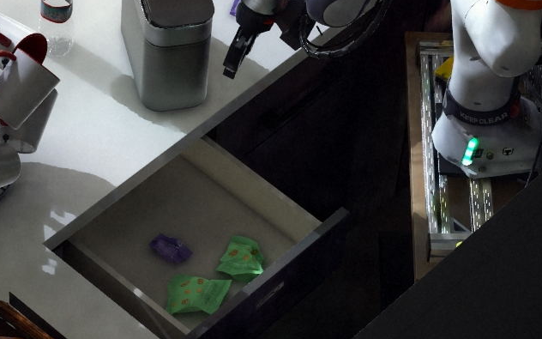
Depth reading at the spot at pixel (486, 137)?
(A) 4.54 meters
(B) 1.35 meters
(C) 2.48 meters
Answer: (A)
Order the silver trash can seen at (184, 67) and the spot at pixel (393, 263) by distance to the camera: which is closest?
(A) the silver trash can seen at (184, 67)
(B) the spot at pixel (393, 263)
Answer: (A)
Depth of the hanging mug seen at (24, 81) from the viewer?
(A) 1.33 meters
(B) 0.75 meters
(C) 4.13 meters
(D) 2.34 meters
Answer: (C)
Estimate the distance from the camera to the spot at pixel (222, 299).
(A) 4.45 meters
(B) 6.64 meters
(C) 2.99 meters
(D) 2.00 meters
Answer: (A)
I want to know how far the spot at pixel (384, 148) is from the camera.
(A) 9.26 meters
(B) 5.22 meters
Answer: (B)
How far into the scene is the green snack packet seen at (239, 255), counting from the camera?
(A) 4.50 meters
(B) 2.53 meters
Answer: (A)
